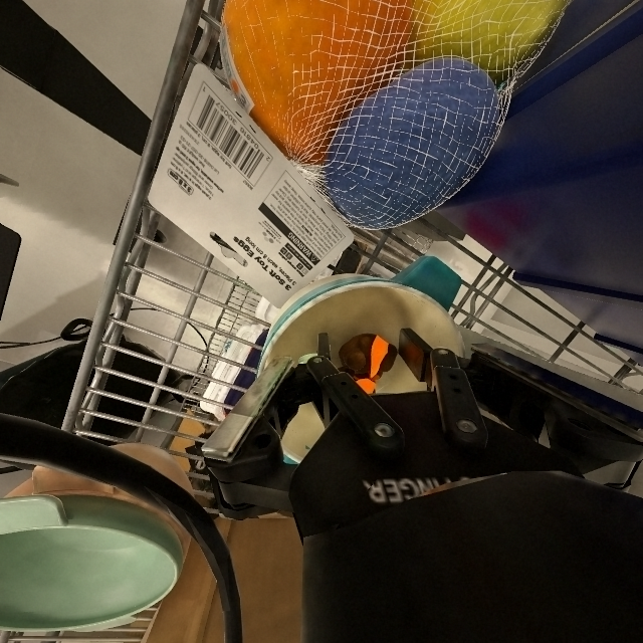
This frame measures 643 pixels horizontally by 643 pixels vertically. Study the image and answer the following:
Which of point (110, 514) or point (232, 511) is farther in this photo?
point (110, 514)

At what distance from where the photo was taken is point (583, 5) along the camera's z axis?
10.0 centimetres

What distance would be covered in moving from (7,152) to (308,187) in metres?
1.123

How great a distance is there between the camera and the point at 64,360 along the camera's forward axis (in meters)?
0.655

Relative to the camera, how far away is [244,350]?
599mm

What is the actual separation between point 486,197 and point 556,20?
0.249 ft

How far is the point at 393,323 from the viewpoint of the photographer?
0.183m

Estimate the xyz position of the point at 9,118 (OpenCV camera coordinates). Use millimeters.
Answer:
(-869, -567, 627)

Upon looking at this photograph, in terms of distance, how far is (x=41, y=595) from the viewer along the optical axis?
0.153 m

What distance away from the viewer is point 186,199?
0.423 ft

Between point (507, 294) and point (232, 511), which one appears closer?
point (232, 511)

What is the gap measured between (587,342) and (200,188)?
115.6cm

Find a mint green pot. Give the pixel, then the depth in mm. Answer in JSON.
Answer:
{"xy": [119, 562], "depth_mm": 174}

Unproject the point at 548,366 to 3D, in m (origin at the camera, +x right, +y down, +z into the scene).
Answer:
(0.115, 0.023, 0.115)

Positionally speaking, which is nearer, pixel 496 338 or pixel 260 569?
pixel 260 569

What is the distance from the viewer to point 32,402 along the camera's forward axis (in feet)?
1.882

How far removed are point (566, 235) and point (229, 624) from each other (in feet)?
0.622

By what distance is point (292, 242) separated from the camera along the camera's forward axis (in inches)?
5.26
